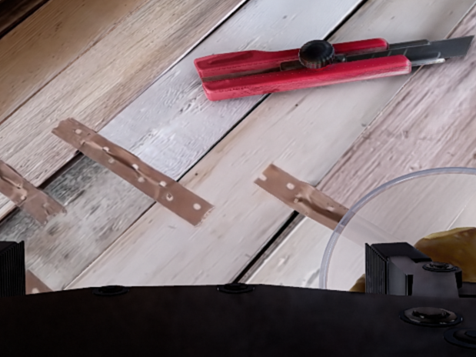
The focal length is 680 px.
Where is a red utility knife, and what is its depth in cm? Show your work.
Pixel: (243, 75)
Opposite edges: (201, 79), (471, 41)
Size in the image = √((471 - 201)² + (79 - 41)²) = 273 px
Physical size ≈ 18.0 cm
Distance from the camera = focal length × physical size / size in the image = 680 × 18.0 / 273 = 44.8 cm
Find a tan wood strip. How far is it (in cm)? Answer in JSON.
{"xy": [70, 31], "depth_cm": 54.2}
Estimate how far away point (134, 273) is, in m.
0.38
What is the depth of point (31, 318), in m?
0.08
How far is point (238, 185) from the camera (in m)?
0.41
